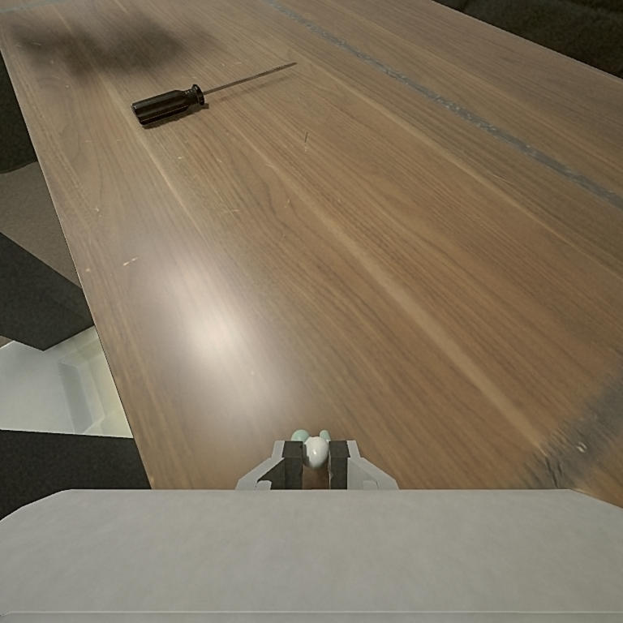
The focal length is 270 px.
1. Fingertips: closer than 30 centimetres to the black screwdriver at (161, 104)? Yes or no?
No
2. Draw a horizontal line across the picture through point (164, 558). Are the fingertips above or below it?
Above
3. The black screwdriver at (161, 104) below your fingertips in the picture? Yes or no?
No
